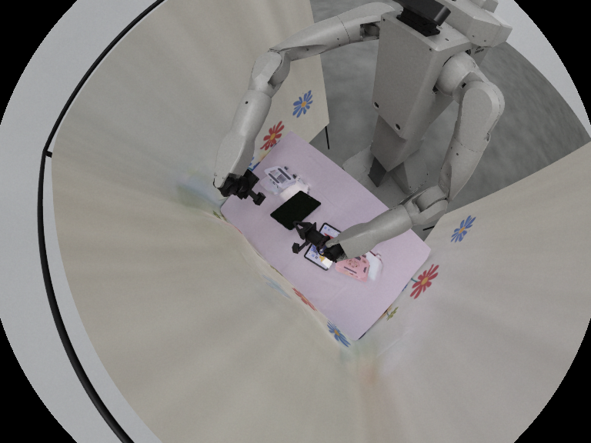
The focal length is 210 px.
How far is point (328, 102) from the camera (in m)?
1.964
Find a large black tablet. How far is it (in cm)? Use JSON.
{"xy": [297, 205], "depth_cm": 98.5}
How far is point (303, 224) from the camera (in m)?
0.907
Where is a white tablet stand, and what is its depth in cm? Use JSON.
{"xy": [275, 187], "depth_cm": 113.0}
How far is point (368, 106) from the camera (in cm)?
187.2
